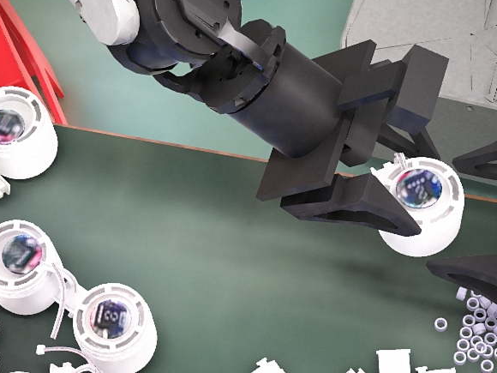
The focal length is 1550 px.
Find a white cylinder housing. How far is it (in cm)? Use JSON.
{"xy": [132, 333], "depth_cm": 104.2}
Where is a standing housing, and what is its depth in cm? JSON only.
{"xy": [20, 256], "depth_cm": 107.4}
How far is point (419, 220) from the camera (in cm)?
99.6
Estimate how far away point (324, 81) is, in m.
0.936
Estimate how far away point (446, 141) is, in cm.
184.0
